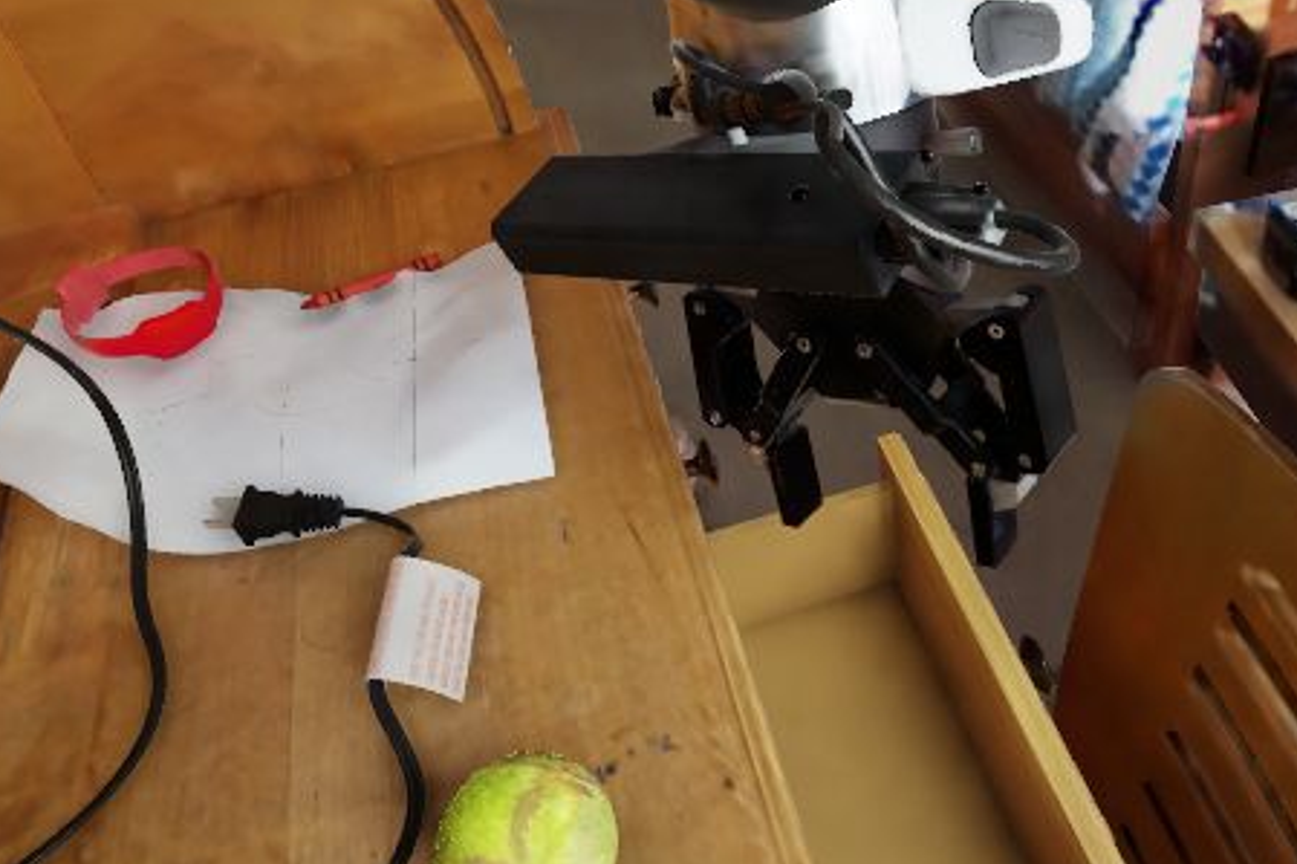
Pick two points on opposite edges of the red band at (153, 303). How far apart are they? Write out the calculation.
Real size ≈ 8.7 cm
Edge pixels: (61, 303), (222, 303)
Apparent size = 222 - 61 = 161 px
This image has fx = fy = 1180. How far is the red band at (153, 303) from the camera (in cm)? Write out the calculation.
Distance from the camera = focal length × real size / apparent size = 1180 × 8.7 / 161 = 63.8 cm
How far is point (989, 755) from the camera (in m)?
0.583
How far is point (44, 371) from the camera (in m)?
0.632
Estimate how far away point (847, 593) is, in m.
0.678
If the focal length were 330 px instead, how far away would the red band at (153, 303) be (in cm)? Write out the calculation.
Distance from the camera = focal length × real size / apparent size = 330 × 8.7 / 161 = 17.8 cm
